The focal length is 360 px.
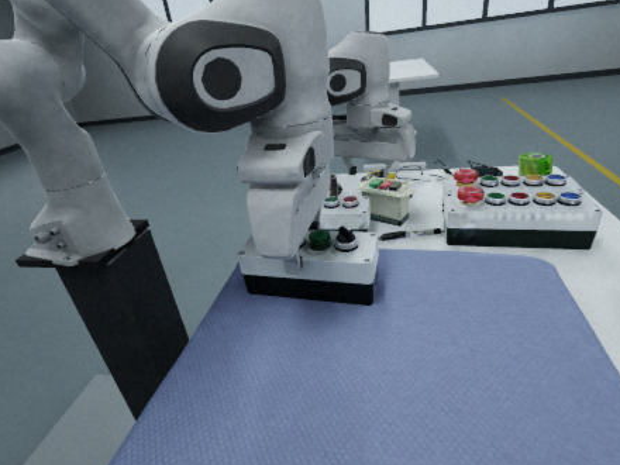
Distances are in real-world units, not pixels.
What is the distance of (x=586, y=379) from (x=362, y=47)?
0.600 metres

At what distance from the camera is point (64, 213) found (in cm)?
65.3

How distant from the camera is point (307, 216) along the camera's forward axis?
0.402 meters

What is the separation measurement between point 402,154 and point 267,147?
1.585ft

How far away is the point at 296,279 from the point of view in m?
0.451

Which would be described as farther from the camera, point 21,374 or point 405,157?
point 21,374

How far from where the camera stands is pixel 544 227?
0.565 m

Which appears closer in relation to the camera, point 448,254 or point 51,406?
point 448,254

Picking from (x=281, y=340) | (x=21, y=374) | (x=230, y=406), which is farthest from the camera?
(x=21, y=374)

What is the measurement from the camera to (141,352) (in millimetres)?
808

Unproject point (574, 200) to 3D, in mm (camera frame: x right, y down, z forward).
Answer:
(390, -48, 557)

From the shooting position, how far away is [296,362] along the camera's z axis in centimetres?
38.0

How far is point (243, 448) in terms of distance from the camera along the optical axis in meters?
0.307

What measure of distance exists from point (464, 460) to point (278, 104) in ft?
1.074

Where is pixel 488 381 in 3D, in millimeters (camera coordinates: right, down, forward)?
(161, 135, 343)

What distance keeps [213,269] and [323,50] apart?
182.5cm

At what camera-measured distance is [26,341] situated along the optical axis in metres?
1.658
